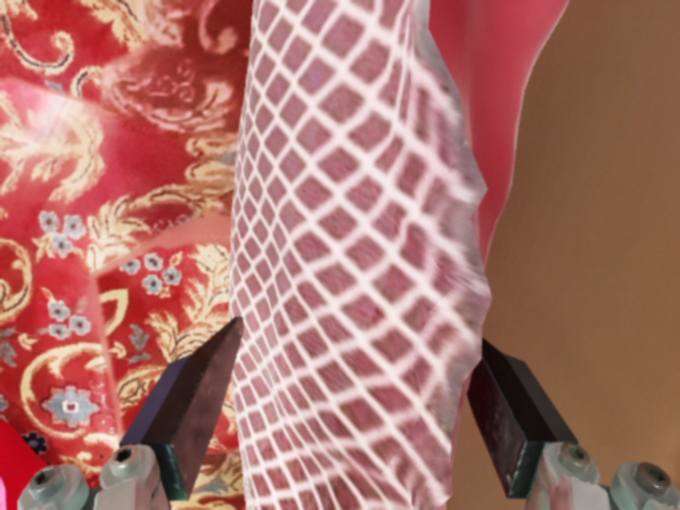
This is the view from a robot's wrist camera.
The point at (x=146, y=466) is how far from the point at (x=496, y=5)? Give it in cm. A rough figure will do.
14
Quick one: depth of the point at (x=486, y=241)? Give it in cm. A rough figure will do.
11
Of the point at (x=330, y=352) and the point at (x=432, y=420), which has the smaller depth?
point at (x=432, y=420)
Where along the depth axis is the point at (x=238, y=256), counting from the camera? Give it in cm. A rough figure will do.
18
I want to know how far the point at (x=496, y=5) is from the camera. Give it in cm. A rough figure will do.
10
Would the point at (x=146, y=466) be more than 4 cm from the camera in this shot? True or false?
True.
